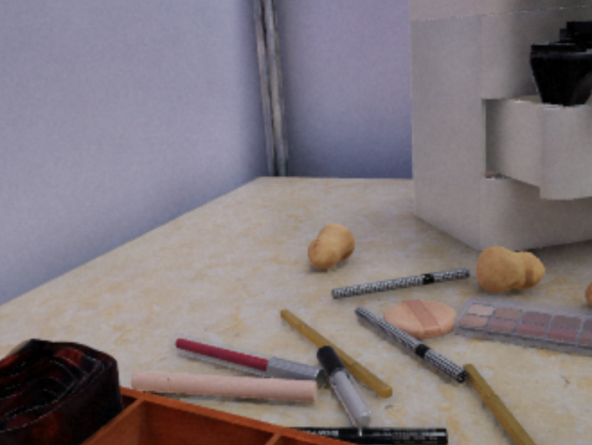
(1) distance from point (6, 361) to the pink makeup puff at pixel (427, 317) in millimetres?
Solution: 306 millimetres or so.
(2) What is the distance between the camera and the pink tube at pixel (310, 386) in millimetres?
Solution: The camera is 419 millimetres from the pink tube at pixel (310, 386).
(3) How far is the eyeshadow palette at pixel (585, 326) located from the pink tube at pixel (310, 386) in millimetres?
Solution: Best guess: 207 millimetres.
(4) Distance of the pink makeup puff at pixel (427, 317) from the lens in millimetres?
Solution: Roughly 509 millimetres from the viewpoint.
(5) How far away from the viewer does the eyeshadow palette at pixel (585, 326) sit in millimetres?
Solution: The eyeshadow palette at pixel (585, 326) sits about 470 millimetres away.
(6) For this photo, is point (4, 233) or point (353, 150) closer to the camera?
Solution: The closer one is point (4, 233).
